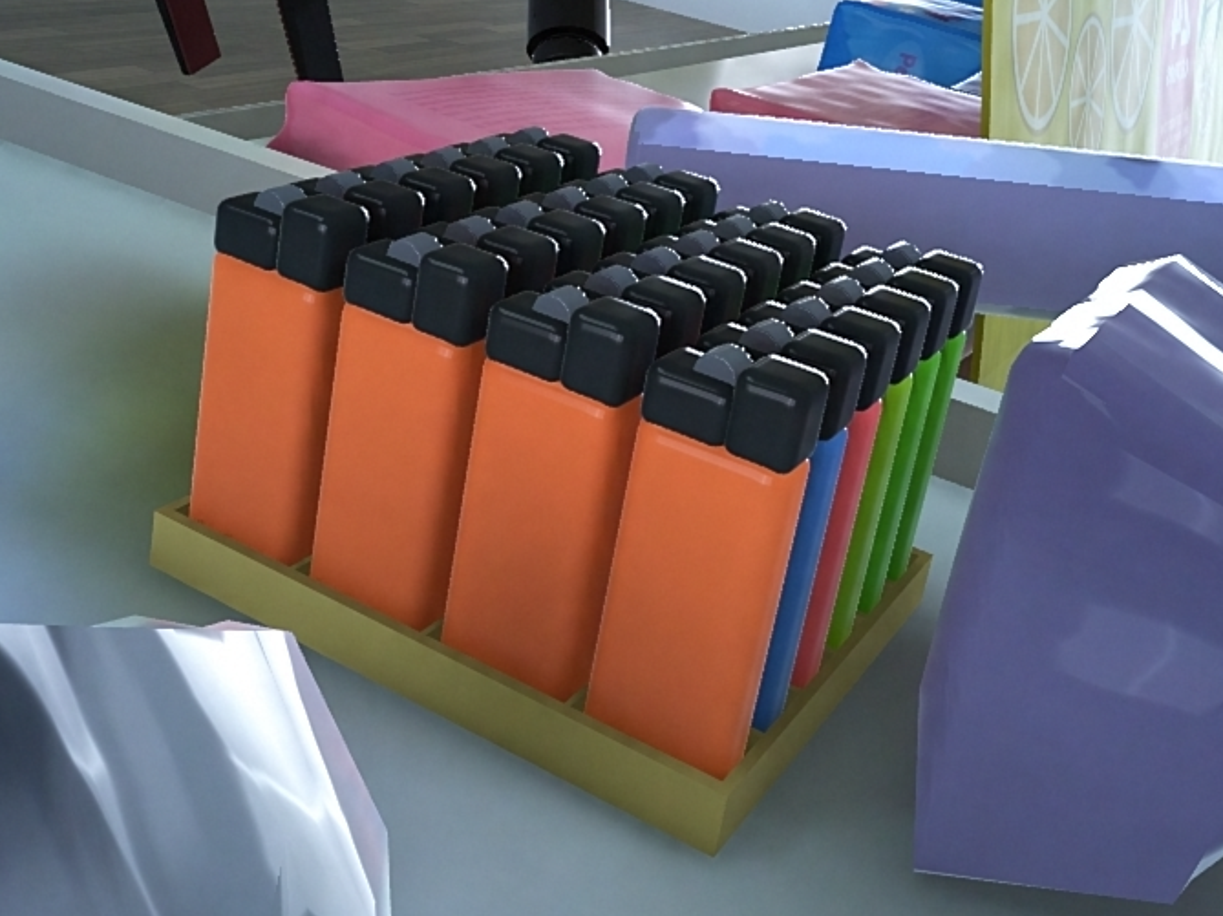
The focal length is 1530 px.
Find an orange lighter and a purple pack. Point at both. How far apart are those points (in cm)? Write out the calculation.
Orange lighter: at (704, 490), depth ≈ 18.2 cm
Purple pack: at (1059, 695), depth ≈ 17.8 cm
Offset across the image ≈ 4.7 cm
Depth offset = 18.2 − 17.8 = 0.4 cm
Distance = √(offset across the image² + depth offset²) = √(4.7² + 0.4²) = 4.7 cm
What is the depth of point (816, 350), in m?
0.187
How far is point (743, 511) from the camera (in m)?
0.180
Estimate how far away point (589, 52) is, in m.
1.290
